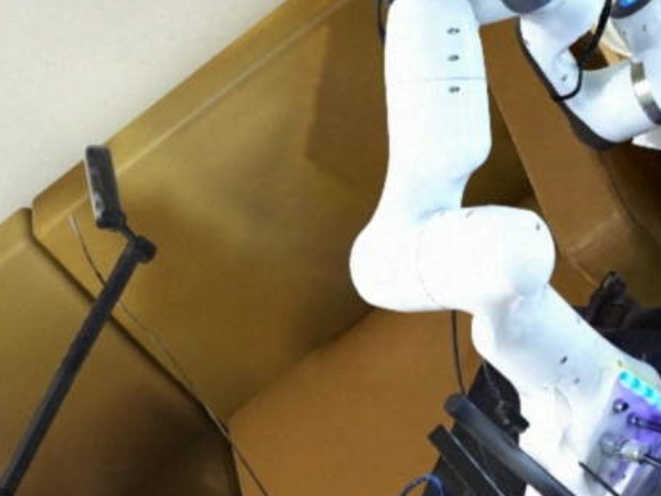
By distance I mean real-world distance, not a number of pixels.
The distance from point x=532, y=391 to point x=290, y=66 is 1.08 metres.
As the crow flies, point x=496, y=295 to point x=234, y=219 is 1.27 metres.
Point x=420, y=434 sits 3.49 metres from the camera.
Straight-line distance, point x=420, y=434 to point x=220, y=310: 0.45 metres.
From where the picture was taken, point x=290, y=66 is about 3.56 metres away.
Point x=234, y=219 has a depth from the camera of 3.67 metres.
Of point x=532, y=391 and point x=220, y=310, the shallower in depth is point x=532, y=391.
Looking through the camera, point x=484, y=289 is about 2.45 metres away.
